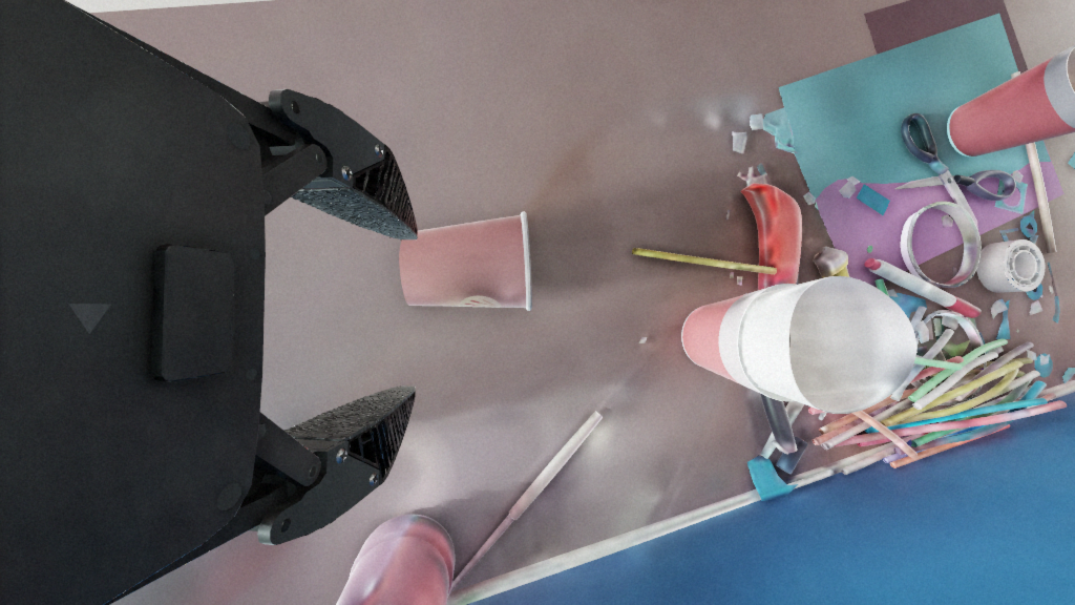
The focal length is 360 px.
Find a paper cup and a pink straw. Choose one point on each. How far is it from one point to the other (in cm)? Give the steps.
Paper cup: at (840, 357), depth ~ 23.9 cm
Pink straw: at (1024, 413), depth ~ 33.2 cm
Gap across the image ~ 25.6 cm
Depth gap = 33.2 - 23.9 = 9.3 cm
Distance = sqrt(gap across the image**2 + depth gap**2) = sqrt(25.6**2 + 9.3**2) = 27.2 cm
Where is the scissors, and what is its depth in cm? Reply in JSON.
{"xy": [948, 180], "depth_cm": 36.5}
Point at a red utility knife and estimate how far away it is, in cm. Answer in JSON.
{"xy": [772, 218], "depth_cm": 32.0}
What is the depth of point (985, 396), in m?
0.34
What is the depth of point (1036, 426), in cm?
33.8
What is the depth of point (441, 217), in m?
0.30
